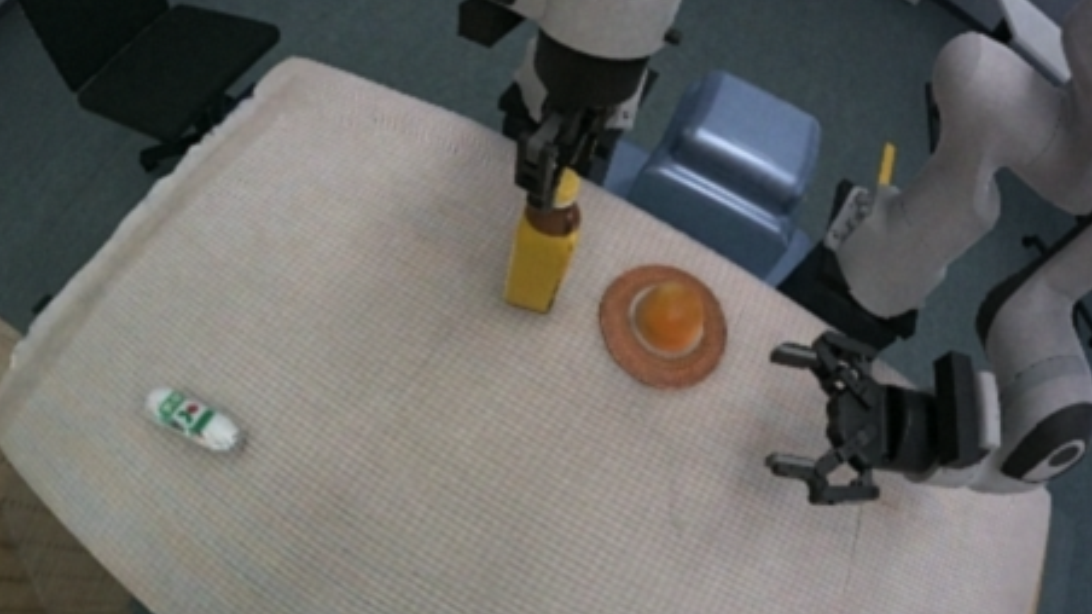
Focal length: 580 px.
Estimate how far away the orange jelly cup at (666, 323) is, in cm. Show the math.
Real size ≈ 8.7 cm
Opposite edges: (666, 280), (666, 357)
Size in pixels = 357 − 280 = 77 px
Depth = focal length × real size / size in pixels = 580 × 8.7 / 77 = 65.5 cm
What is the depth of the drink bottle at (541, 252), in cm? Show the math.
Real size ≈ 5.8 cm
Opposite edges: (512, 245), (572, 260)
Size in pixels = √((572 − 512)² + (260 − 245)²) = 62 px
Depth = focal length × real size / size in pixels = 580 × 5.8 / 62 = 54.3 cm
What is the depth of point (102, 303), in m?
0.624
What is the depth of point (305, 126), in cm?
74.0
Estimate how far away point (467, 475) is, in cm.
57.6
